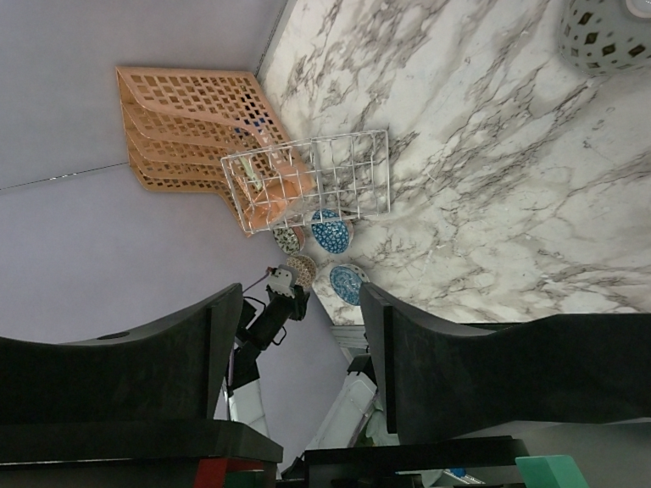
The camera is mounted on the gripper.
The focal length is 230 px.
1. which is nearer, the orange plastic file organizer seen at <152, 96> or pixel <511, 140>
Comparing how far the orange plastic file organizer seen at <152, 96> and pixel <511, 140> are from the camera, the nearer is pixel <511, 140>.
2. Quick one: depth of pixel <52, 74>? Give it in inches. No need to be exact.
The z-distance from the camera to pixel <52, 74> is 14 in.
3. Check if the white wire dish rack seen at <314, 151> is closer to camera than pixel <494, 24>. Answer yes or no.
No.
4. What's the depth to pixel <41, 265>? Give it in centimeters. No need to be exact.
Pixel <41, 265> has a depth from the camera of 51 cm.
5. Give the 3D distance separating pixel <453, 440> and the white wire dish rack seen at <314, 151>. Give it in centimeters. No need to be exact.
A string stretched from pixel <453, 440> to the white wire dish rack seen at <314, 151> would measure 55 cm.
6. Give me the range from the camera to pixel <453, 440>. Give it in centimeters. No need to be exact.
The z-distance from the camera to pixel <453, 440> is 6 cm.
